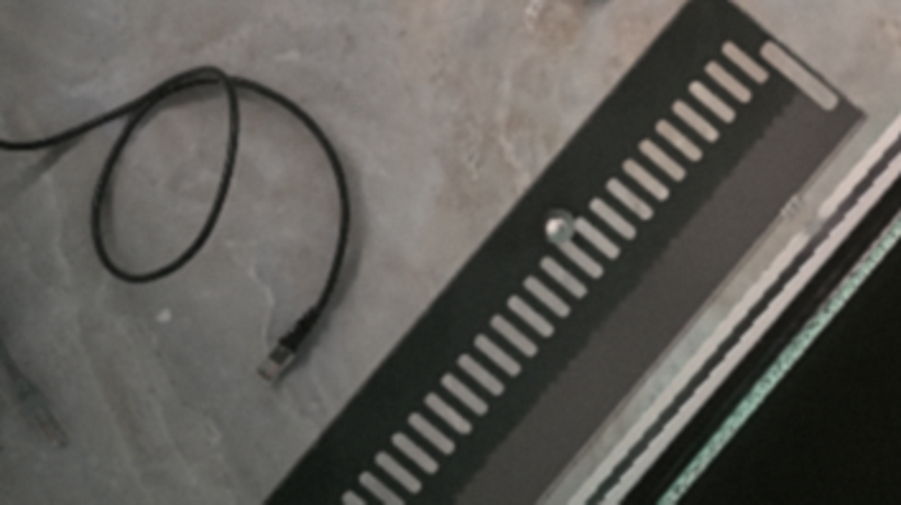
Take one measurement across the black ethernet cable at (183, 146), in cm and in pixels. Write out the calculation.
True size ≈ 13.5 cm
Opposite edges: (102, 264), (233, 76)
Apparent size = √((233 − 102)² + (264 − 76)²) = 229 px
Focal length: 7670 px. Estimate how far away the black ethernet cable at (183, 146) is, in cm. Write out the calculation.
Distance from the camera = focal length × true size / apparent size = 7670 × 13.5 / 229 = 452.2 cm
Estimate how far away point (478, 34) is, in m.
4.30
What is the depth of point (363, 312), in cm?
430.0
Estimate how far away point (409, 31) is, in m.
4.30
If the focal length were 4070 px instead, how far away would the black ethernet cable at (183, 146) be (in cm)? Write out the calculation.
Distance from the camera = focal length × true size / apparent size = 4070 × 13.5 / 229 = 239.9 cm
